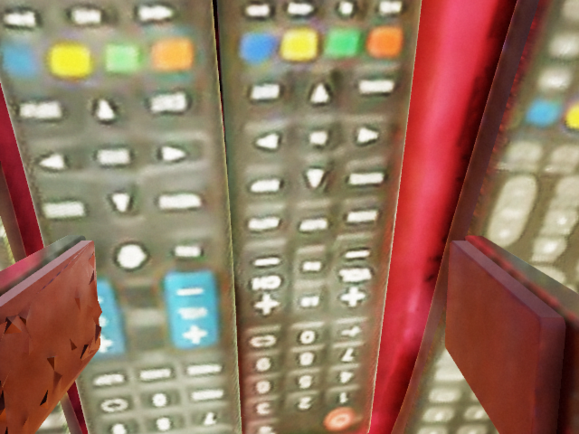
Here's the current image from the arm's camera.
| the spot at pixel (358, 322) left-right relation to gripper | right |
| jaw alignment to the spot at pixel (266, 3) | left 0 cm / up 6 cm |
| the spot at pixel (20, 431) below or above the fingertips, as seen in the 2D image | below |
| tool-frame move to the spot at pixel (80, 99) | left 4 cm / up 4 cm / forward 2 cm |
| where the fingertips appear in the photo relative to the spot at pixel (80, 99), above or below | below |
